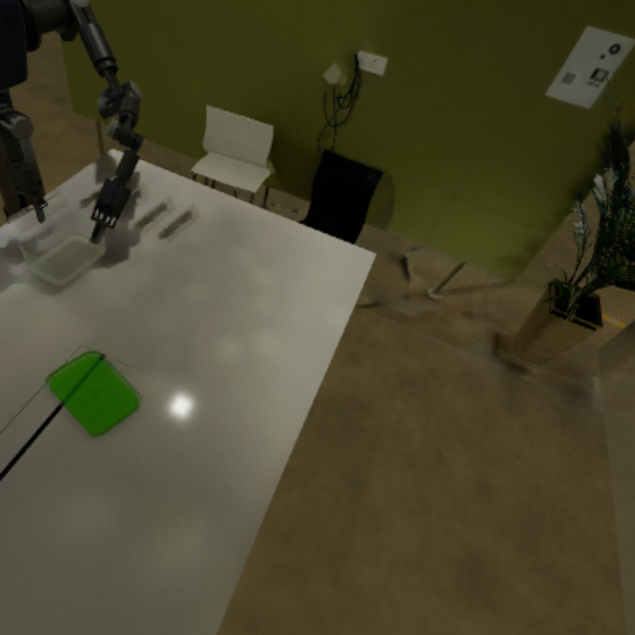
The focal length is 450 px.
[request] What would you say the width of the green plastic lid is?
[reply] 0.5 feet
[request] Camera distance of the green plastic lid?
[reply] 3.9 feet
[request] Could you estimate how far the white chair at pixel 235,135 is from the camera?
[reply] 9.3 feet
